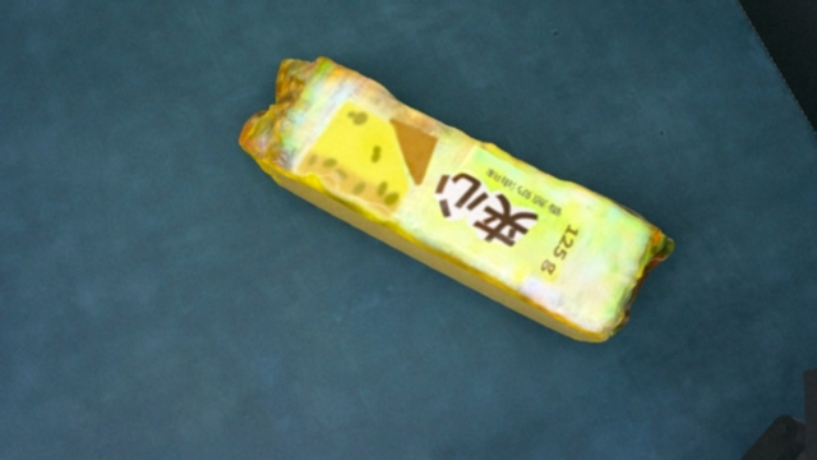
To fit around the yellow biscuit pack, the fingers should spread 2.6 in.
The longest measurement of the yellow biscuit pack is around 7.6 in.
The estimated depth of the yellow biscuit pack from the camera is 16.4 in.
